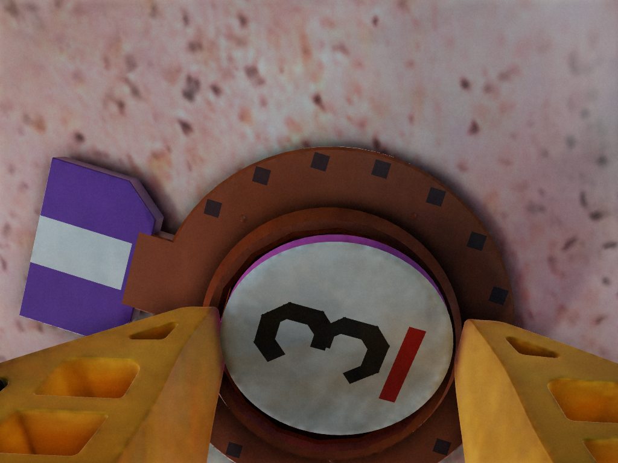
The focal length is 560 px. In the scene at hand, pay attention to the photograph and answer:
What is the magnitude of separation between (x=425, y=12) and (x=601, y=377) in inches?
2.76

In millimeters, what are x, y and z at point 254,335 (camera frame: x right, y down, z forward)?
(-9, 18, 96)

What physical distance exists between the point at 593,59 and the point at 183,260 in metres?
0.087

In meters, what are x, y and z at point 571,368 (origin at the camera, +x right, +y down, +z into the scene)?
(0.035, 0.018, 0.075)

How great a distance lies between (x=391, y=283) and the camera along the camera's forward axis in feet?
0.296

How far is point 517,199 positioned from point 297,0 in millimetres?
57

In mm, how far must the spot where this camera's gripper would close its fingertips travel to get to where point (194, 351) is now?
26

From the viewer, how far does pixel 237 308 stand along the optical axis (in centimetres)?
9.4

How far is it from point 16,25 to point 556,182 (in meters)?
0.111

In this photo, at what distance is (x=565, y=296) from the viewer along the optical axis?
112 mm

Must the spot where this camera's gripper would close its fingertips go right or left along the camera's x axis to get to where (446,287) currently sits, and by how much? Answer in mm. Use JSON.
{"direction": "right", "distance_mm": 20}

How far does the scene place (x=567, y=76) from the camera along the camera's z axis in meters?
0.105

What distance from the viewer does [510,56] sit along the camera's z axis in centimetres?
10.5

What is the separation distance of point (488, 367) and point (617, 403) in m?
0.017

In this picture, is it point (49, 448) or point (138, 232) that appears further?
point (138, 232)

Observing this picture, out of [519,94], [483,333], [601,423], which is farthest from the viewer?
[519,94]

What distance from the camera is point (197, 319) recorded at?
0.089m

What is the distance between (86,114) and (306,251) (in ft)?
0.189

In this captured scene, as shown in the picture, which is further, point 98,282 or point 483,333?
point 98,282

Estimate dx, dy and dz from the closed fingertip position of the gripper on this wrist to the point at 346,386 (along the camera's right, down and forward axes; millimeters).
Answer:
(2, 9, 1)

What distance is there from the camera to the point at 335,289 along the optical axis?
9.1 centimetres

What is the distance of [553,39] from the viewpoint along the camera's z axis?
104mm

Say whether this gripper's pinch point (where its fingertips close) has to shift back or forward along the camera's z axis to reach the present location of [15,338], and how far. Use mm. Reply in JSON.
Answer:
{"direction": "forward", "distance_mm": 24}

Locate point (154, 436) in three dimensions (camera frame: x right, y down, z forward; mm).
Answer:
(-18, 24, 66)

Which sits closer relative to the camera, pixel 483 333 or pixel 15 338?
pixel 483 333

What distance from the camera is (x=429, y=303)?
91 millimetres

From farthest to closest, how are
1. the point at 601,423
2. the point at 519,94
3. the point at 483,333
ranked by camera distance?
1. the point at 519,94
2. the point at 483,333
3. the point at 601,423
